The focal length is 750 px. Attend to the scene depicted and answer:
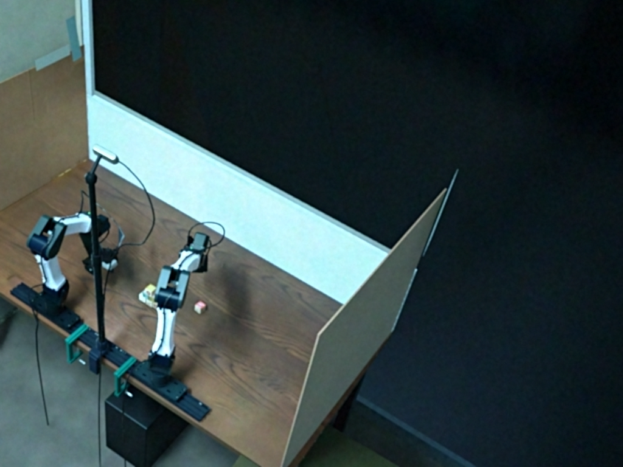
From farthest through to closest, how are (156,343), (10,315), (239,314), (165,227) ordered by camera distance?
1. (10,315)
2. (165,227)
3. (239,314)
4. (156,343)

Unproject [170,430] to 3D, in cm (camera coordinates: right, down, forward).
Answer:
(-60.8, 84.6, 322.5)

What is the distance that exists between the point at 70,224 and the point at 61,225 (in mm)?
71

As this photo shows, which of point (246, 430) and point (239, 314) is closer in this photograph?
point (246, 430)

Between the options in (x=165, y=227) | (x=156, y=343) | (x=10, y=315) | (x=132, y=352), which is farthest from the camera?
(x=10, y=315)

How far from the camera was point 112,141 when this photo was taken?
3.34 metres

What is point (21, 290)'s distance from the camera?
286.5 cm

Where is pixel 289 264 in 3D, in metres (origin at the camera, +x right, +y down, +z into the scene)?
(-0.094, 0.132, 3.160)

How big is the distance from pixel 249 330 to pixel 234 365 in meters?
0.18

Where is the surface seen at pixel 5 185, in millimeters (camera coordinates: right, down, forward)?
(-1269, -198, 3107)

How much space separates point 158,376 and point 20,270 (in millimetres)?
787

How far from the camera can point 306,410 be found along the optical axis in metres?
2.34

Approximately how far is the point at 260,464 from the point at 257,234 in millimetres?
1002

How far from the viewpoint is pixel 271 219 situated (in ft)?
10.05

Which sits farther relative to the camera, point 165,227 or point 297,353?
point 165,227

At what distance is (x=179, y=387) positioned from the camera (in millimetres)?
2651

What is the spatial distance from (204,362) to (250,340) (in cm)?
20.7

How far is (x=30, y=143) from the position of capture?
310.6 cm

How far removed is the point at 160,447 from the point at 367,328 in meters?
1.23

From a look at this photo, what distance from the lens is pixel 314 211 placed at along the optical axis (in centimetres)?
293.7

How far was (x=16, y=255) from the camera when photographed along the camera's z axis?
300.2 cm

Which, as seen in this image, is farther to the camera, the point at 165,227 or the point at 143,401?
the point at 165,227

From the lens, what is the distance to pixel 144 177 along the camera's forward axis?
3.35m
